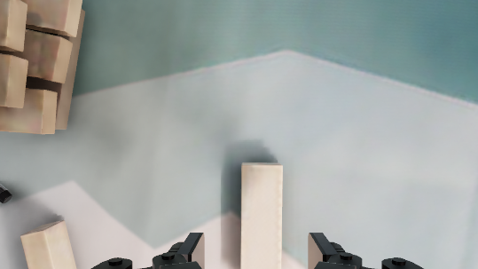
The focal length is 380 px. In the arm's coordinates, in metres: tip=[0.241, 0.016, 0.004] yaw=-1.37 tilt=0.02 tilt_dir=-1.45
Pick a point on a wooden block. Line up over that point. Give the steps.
Wooden block: at (254, 195)
Where the gripper would land: (254, 232)
Error right in the picture ≈ -0.001 m
Error up in the picture ≈ 0.023 m
Picture right, in the arm's axes = (cos(yaw), sin(yaw)) = (cos(-1.37), sin(-1.37)) = (0.199, -0.980)
Picture up, in the arm's axes = (-sin(yaw), cos(yaw)) = (0.980, 0.199)
Move = error right * picture right + error up * picture up = -0.001 * (0.199, -0.980) + 0.023 * (0.980, 0.199) = (0.022, 0.006) m
New position = tip + move = (0.241, 0.016) + (0.022, 0.006) = (0.263, 0.022) m
Length of the move = sqrt(0.022^2 + 0.006^2) = 0.023 m
Lined up already (within 0.02 m)? 0.023 >= 0.02, so no
